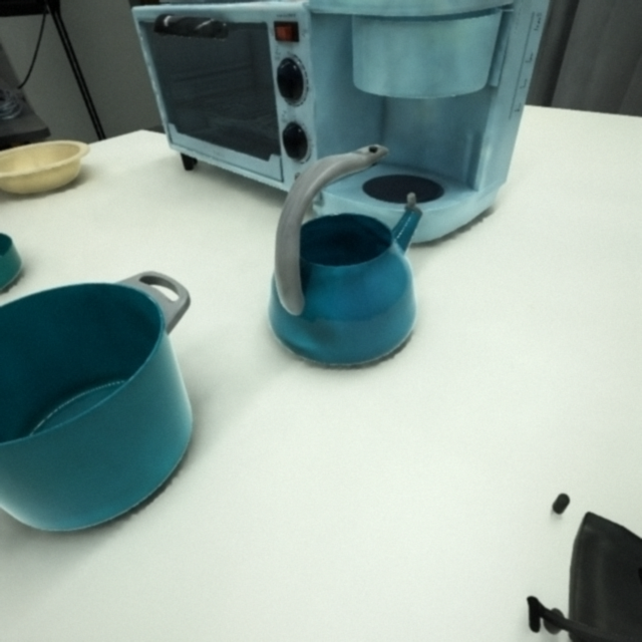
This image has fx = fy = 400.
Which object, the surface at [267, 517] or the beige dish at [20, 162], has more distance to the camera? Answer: beige dish at [20, 162]
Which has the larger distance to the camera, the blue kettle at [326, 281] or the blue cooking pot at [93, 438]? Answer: blue kettle
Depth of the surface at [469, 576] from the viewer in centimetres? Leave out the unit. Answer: 18.7
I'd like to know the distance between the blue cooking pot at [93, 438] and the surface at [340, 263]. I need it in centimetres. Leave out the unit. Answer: 25.6
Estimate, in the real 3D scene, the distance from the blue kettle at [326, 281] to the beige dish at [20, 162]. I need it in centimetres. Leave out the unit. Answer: 63.6
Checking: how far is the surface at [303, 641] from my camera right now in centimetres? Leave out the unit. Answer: 17.1
